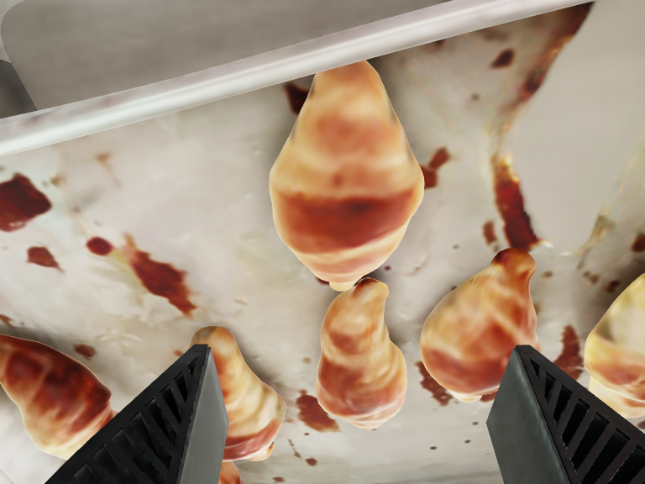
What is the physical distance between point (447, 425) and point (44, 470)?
0.210m

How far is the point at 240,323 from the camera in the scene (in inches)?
8.28

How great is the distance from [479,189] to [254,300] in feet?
0.326

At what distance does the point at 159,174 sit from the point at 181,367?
93 mm

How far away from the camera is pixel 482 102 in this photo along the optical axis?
0.146 metres

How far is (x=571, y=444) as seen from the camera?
7.6 centimetres

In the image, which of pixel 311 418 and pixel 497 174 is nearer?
pixel 497 174

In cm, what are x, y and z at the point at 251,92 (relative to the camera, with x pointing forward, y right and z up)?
(14.5, -2.1, 4.5)

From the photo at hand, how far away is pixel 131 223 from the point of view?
176 millimetres

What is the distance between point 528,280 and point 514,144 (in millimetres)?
60

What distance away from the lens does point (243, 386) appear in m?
0.213

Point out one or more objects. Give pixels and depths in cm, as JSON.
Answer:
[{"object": "croissant", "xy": [341, 173], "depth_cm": 13.0}]

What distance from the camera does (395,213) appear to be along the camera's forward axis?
0.137m

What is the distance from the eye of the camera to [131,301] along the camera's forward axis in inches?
7.94

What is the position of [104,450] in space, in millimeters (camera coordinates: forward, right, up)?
(77, -35, -34)

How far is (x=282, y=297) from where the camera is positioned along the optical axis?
0.655 ft

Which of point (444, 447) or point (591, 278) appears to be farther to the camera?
point (444, 447)

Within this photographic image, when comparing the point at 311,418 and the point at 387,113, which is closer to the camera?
the point at 387,113
